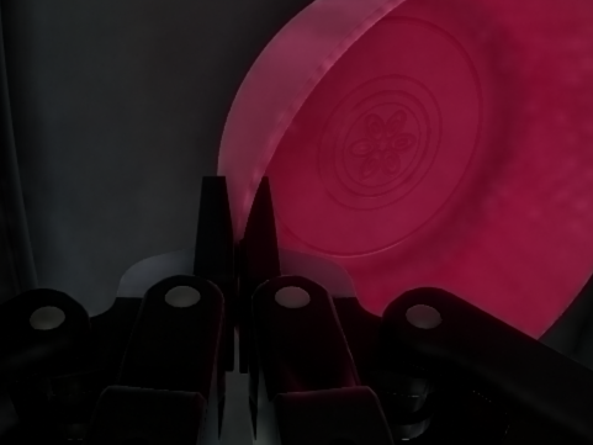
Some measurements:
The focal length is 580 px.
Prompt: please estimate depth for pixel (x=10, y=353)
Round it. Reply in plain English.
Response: The picture puts pixel (x=10, y=353) at a depth of 0.07 m.

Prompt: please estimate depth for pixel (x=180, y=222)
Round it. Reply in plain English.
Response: The picture puts pixel (x=180, y=222) at a depth of 0.17 m.

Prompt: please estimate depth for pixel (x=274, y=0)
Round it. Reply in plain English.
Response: The picture puts pixel (x=274, y=0) at a depth of 0.15 m.

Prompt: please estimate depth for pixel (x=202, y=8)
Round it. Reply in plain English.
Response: The picture puts pixel (x=202, y=8) at a depth of 0.14 m.

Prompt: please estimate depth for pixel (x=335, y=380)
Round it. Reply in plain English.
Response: The picture puts pixel (x=335, y=380) at a depth of 0.07 m.

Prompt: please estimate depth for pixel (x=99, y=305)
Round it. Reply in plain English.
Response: The picture puts pixel (x=99, y=305) at a depth of 0.18 m.

